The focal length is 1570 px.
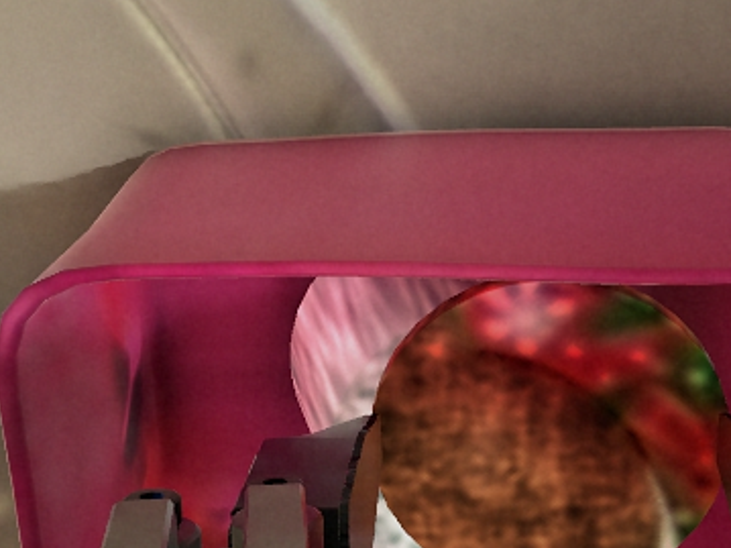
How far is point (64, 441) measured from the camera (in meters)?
0.22

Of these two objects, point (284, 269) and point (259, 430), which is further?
point (259, 430)

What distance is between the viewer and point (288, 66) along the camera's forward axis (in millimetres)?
251

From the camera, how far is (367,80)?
0.25 meters

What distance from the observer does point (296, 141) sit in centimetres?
25.1

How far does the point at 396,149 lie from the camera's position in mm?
242

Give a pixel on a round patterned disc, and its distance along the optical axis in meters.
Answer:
(483, 471), 0.233 meters

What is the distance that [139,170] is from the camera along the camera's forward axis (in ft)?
0.82

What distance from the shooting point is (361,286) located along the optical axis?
25.0cm

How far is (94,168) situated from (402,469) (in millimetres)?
73

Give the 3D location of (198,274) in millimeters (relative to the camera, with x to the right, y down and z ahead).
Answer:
(-21, 0, 195)

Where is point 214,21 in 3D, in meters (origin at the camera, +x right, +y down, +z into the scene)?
(-0.024, -0.040, 0.248)

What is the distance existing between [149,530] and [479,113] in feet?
0.40

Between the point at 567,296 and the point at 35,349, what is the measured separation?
0.241 feet

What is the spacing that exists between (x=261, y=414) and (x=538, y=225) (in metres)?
0.08

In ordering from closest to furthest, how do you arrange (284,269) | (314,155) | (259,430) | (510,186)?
(284,269), (510,186), (314,155), (259,430)

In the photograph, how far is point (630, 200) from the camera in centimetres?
21.5

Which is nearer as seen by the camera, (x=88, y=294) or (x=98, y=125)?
(x=88, y=294)
